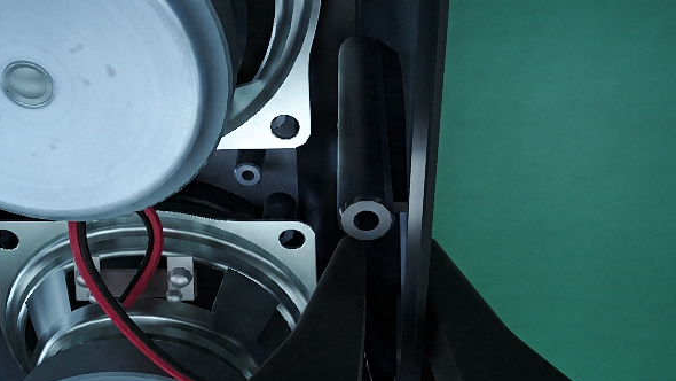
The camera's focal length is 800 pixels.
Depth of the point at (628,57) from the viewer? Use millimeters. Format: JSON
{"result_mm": 171}
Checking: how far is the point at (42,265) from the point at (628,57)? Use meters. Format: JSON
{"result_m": 0.126}
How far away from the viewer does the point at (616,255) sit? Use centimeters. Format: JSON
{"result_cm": 20.4}
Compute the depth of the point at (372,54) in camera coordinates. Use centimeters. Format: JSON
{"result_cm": 11.0}
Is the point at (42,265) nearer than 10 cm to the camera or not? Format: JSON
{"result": false}
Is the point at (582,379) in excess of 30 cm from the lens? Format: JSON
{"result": false}
